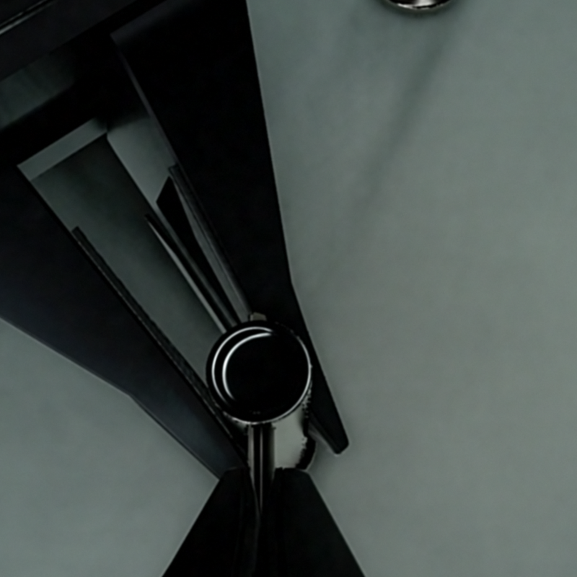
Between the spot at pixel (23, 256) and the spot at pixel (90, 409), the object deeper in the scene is the spot at pixel (90, 409).
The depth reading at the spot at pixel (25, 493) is 155 millimetres.
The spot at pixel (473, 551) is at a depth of 152 millimetres.
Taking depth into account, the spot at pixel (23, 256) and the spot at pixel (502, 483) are 106 millimetres apart.
